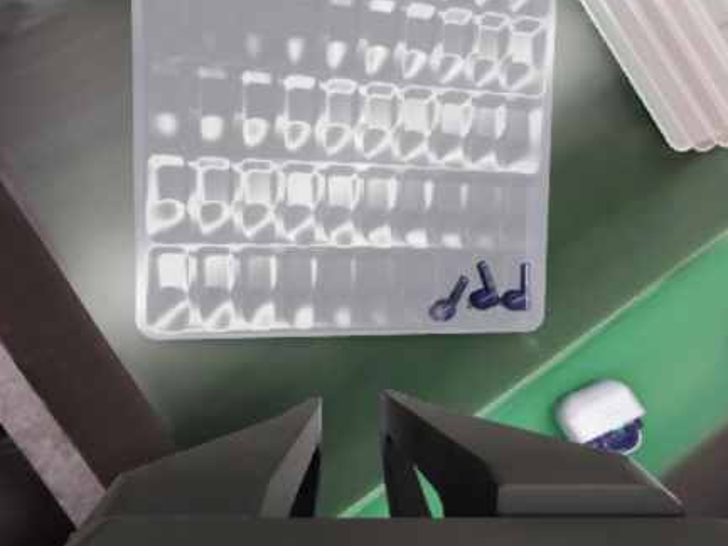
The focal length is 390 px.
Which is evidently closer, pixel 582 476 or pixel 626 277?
pixel 582 476

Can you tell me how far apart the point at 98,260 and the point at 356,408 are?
18.5cm

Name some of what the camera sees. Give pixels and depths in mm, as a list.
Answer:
- translucent plastic tray (344,71): 248 mm

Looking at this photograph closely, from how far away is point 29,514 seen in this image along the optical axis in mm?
175

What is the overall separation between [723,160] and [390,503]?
0.396 m

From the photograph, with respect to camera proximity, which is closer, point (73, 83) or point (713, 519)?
point (713, 519)

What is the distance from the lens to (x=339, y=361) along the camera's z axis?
25.6cm

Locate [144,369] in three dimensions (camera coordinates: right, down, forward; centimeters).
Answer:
(-13.6, 6.0, 22.3)

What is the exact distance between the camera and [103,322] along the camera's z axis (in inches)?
8.54

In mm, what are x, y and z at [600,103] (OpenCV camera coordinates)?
(171, -123, 305)

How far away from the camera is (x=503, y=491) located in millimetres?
40

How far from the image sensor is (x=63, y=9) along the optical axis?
8.21 inches

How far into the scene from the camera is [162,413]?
22.7 centimetres

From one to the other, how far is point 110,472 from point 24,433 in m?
0.037

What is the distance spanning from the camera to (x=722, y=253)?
34.5cm

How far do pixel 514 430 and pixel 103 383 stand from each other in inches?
8.24

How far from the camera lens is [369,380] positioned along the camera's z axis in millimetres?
262
